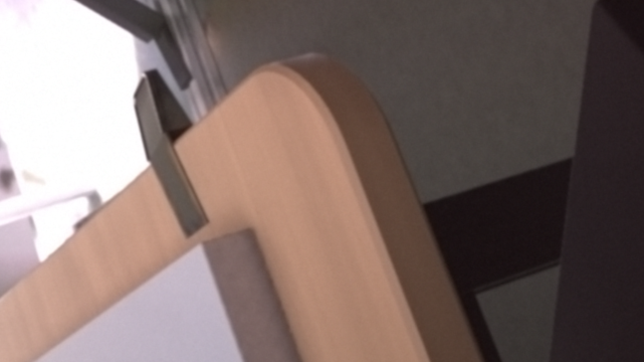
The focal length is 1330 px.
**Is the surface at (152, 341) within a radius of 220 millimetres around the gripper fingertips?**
no

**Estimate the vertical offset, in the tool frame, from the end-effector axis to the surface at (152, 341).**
down: 254 millimetres

